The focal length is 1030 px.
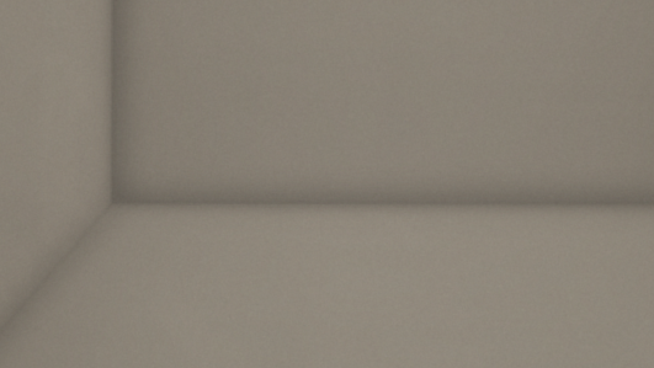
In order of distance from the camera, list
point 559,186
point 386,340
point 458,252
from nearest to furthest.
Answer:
point 386,340 < point 458,252 < point 559,186

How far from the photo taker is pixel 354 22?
0.155m

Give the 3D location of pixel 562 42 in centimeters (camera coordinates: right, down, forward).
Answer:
(3.6, -2.1, 15.4)

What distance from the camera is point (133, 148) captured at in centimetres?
16.1

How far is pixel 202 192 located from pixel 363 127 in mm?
27

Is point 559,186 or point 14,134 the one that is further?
point 559,186

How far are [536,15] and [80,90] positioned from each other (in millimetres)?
68

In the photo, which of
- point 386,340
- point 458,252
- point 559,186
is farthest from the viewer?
point 559,186

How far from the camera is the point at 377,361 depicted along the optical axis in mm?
106

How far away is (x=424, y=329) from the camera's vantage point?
0.375 feet

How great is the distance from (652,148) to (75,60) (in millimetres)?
87

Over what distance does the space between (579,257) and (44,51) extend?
7.3 cm

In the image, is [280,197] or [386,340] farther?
[280,197]

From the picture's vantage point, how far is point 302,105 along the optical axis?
15.8cm

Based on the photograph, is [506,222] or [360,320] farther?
[506,222]

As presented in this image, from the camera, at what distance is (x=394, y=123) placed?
0.158m

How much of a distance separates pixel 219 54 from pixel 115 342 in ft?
0.192

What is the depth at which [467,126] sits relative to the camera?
0.158 metres

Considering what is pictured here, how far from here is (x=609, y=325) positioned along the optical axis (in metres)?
0.115

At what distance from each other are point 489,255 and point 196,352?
46 millimetres

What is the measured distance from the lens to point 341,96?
0.157 meters

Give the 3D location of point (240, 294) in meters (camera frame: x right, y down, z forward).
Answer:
(-0.010, 0.013, 0.125)

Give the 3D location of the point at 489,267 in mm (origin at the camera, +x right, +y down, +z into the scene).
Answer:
(21, 11, 133)
